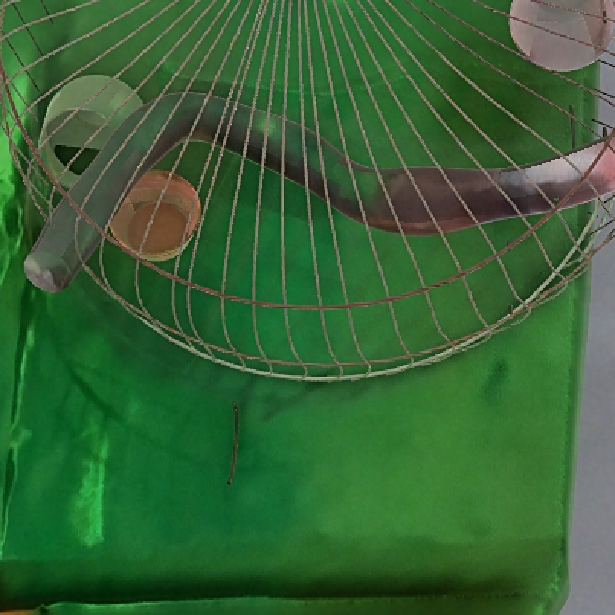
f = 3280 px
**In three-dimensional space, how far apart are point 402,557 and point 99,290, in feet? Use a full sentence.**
The distance of point 402,557 from point 99,290 is about 1.0 feet.

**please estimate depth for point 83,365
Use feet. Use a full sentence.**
The z-distance from the camera to point 83,365 is 8.1 feet.

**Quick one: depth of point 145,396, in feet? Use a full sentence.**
Relative to the camera, point 145,396 sits at a depth of 8.1 feet.

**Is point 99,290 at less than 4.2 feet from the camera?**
no

